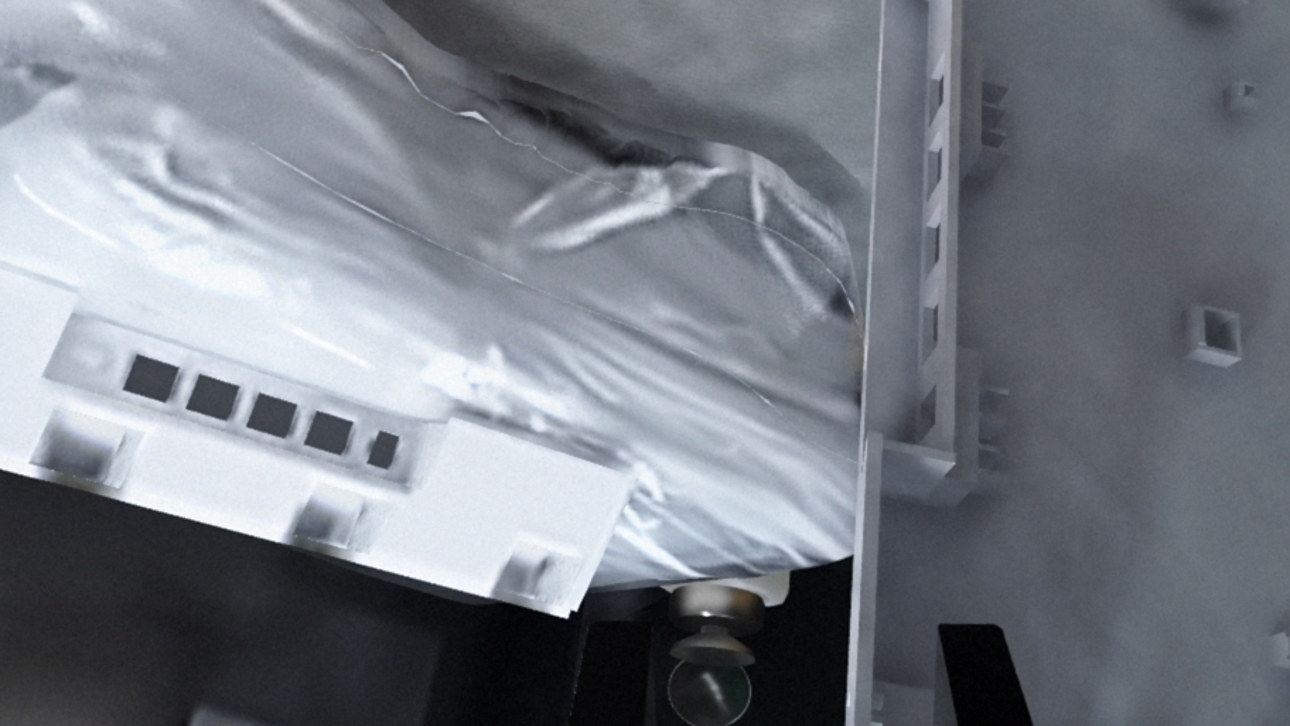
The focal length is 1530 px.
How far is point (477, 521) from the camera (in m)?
0.415
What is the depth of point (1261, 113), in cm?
34.6
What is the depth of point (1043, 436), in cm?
29.0
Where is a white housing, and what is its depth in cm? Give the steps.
Location: (374, 470)
Edge pixels: (265, 538), (314, 390)
Size in the image = √((314 - 265)² + (538 - 390)²) = 156 px
Real size ≈ 3.9 cm
Distance from the camera = focal length · real size / size in the image = 1530 · 3.9 / 156 = 38.2 cm
